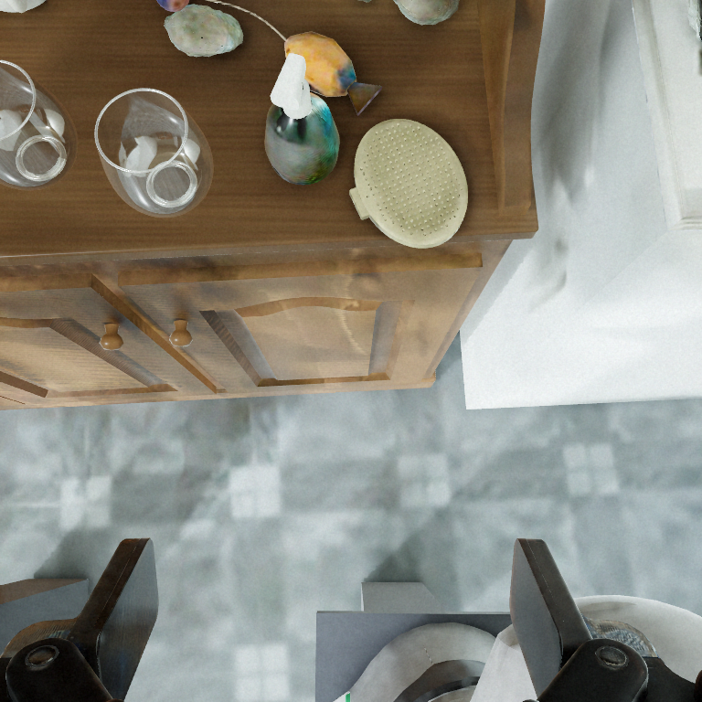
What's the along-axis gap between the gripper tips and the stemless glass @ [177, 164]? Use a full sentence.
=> Ignoring sideways offset, the stemless glass @ [177, 164] is ahead of the fingertips along the tool axis by 38.1 centimeters.
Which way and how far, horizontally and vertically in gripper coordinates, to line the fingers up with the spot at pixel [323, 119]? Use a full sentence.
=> Aligning the claw with the spot at pixel [323, 119] in the gripper's frame takes 1.8 centimeters to the left and 11.4 centimeters up.
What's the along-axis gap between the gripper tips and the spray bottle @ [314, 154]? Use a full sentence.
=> Ignoring sideways offset, the spray bottle @ [314, 154] is ahead of the fingertips along the tool axis by 43.1 centimeters.
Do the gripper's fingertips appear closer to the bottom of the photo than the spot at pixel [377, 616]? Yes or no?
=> No.
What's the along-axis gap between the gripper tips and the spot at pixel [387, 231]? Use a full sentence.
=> Ignoring sideways offset, the spot at pixel [387, 231] is ahead of the fingertips along the tool axis by 43.5 centimeters.
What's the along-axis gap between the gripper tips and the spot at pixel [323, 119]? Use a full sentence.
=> Ignoring sideways offset, the spot at pixel [323, 119] is ahead of the fingertips along the tool axis by 42.5 centimeters.
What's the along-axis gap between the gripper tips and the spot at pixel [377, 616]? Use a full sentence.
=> Ignoring sideways offset, the spot at pixel [377, 616] is ahead of the fingertips along the tool axis by 29.1 centimeters.
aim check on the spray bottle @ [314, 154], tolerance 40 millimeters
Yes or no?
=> no
